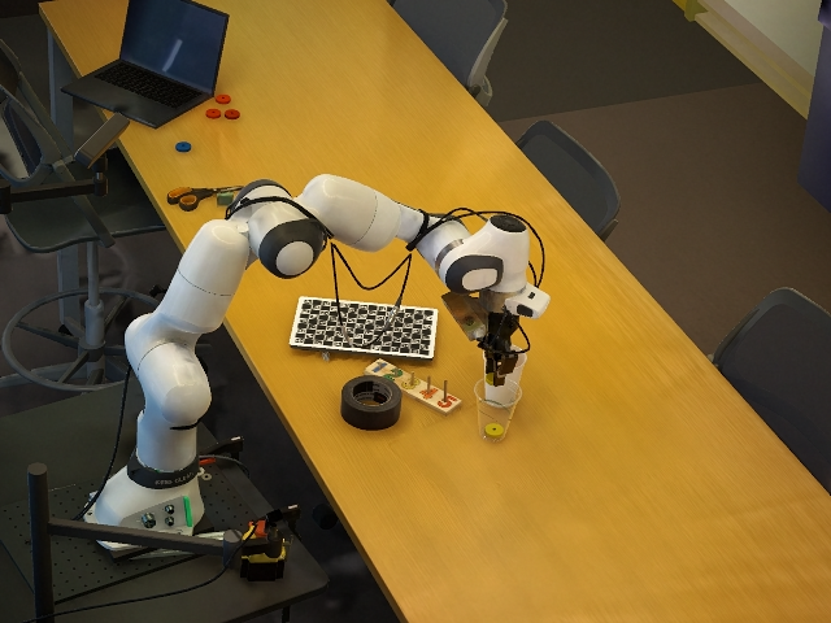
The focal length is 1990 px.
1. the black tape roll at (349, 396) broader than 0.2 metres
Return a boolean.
false
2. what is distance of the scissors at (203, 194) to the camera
4.58 metres
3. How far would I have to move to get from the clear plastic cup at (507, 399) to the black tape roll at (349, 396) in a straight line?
0.31 metres
